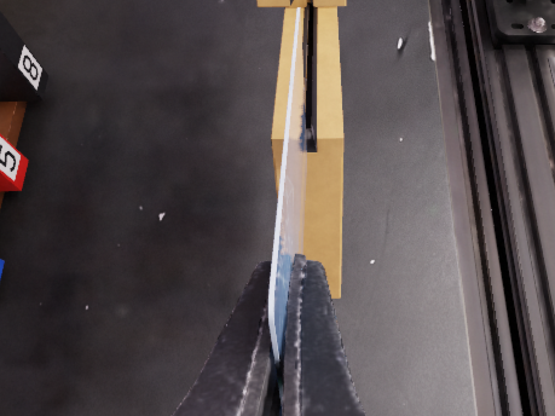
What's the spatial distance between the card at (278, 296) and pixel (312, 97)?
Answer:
4.8 inches
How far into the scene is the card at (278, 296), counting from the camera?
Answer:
3.0 inches
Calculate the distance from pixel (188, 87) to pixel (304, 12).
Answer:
9.6 inches
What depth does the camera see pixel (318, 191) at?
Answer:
7.4 inches
